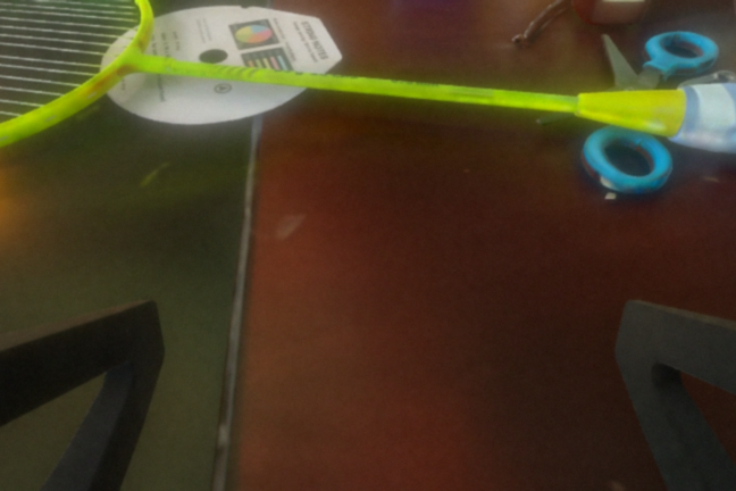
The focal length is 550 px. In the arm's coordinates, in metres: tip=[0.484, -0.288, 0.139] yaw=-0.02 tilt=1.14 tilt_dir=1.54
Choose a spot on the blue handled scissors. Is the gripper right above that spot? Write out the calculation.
Blue handled scissors: pixel (625, 80)
Where the gripper would land: (382, 428)
Error right in the image ≈ 0.125 m
Error up in the image ≈ 0.179 m
Image right, in the arm's axes = (cos(yaw), sin(yaw)) = (cos(-0.02), sin(-0.02)) = (1.000, -0.020)
Image up, in the arm's axes = (-sin(yaw), cos(yaw)) = (0.020, 1.000)
Move = error right * image right + error up * image up = 0.125 * (1.000, -0.020) + 0.179 * (0.020, 1.000) = (0.129, 0.176) m
New position = tip + move = (0.484, -0.288) + (0.129, 0.176) = (0.613, -0.112) m
Length of the move = sqrt(0.129^2 + 0.176^2) = 0.218 m
Lined up (within 0.02 m)? 0.218 >= 0.02, so no
